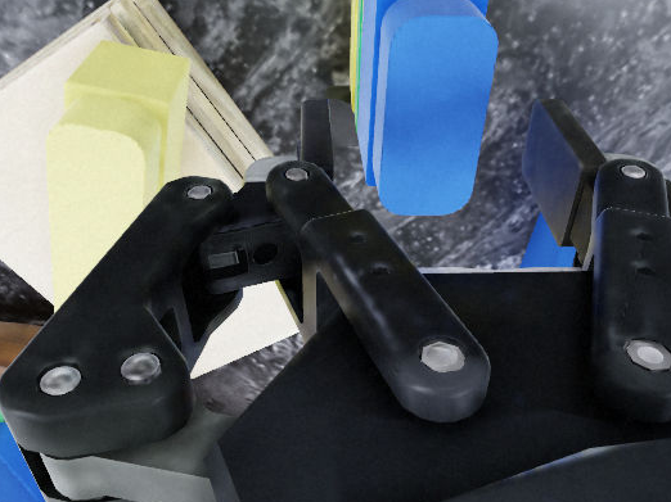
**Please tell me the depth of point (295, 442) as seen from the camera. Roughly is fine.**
around 8 centimetres

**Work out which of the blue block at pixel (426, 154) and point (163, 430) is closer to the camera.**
point (163, 430)

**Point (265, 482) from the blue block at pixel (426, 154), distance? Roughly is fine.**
around 13 centimetres

